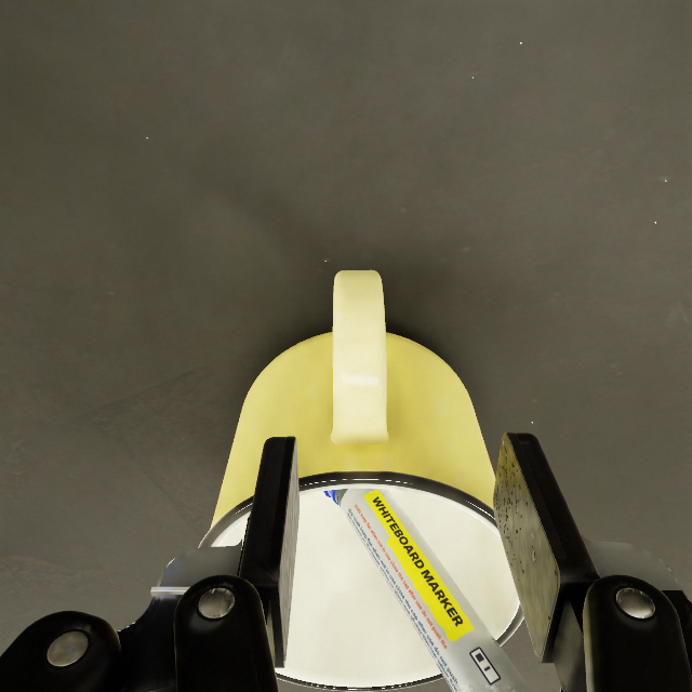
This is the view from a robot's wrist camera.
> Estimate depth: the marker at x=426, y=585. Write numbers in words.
one hundred seventy millimetres
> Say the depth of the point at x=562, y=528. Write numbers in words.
ninety-nine millimetres
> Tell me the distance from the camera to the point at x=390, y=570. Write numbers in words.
one hundred seventy-nine millimetres
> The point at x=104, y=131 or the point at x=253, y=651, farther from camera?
the point at x=104, y=131
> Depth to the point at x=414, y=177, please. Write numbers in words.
one hundred ninety-three millimetres
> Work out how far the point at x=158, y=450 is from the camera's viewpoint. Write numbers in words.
two hundred fifty-five millimetres
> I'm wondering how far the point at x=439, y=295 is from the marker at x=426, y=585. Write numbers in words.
ninety-six millimetres
